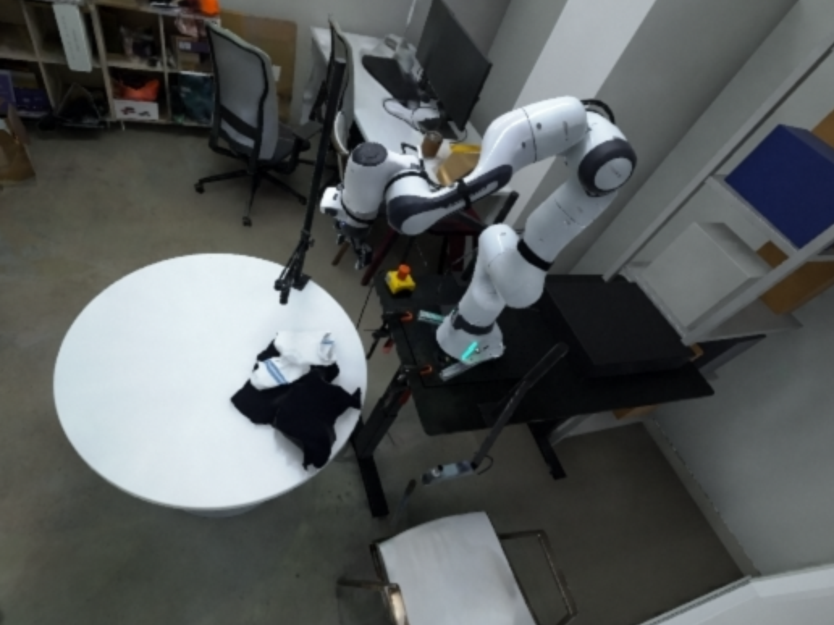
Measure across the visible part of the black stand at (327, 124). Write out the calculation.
Actual size ≈ 51.3 cm
Edge pixels: (306, 230), (341, 58)
Size in pixels = √((341 - 306)² + (230 - 58)²) = 176 px
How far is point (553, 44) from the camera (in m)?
2.093
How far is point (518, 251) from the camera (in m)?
1.075
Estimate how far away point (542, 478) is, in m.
2.201
